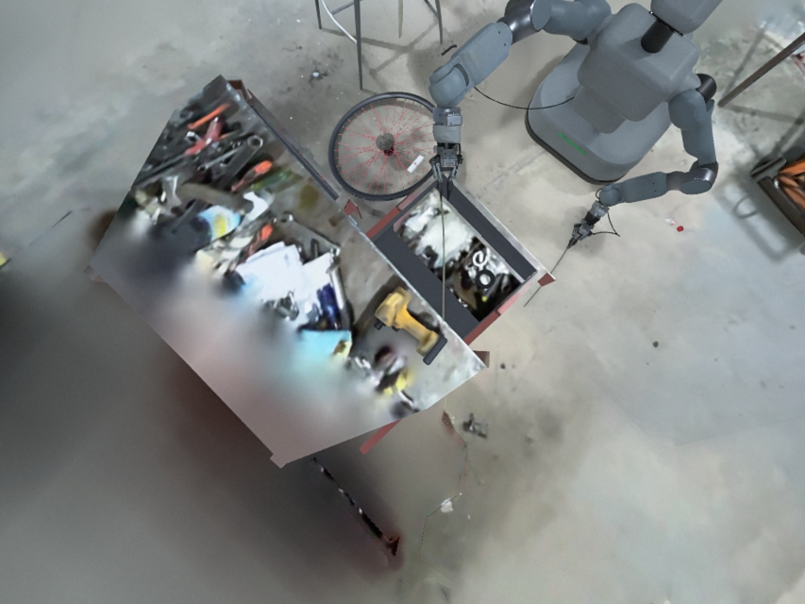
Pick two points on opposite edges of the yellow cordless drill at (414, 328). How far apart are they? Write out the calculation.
Physical span ~ 19.3 cm
Edges: (382, 302), (441, 349)
Span in the image = sqrt((441 - 382)**2 + (349 - 302)**2) = 75 px
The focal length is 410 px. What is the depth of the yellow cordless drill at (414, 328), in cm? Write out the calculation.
Distance = focal length * physical span / span in the image = 410 * 19.3 / 75 = 105.5 cm
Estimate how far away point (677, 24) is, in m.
1.075
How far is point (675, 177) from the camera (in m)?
1.591
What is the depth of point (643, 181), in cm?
168.6
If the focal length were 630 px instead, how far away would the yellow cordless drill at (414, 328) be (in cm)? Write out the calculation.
Distance = focal length * physical span / span in the image = 630 * 19.3 / 75 = 162.1 cm
